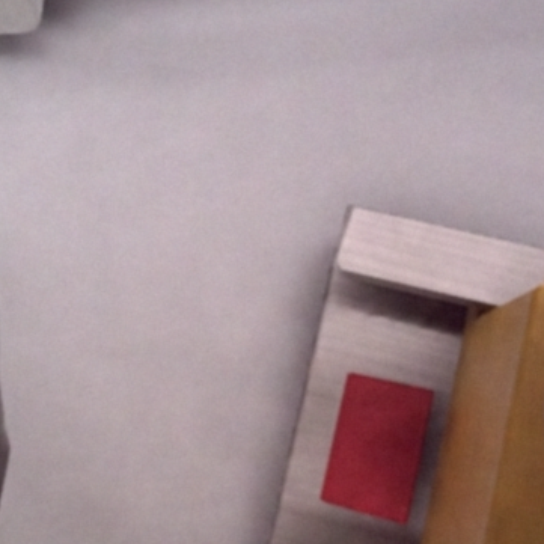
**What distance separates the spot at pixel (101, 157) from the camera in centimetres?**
17.9 centimetres

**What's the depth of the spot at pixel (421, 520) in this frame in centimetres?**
16.1 centimetres

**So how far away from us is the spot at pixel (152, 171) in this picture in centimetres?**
17.9 centimetres

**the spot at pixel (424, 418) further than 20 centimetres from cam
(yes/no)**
no

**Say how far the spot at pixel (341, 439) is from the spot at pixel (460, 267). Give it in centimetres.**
3.3 centimetres

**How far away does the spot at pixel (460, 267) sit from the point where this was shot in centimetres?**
14.9 centimetres

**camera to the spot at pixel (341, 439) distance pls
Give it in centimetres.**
16.2 centimetres

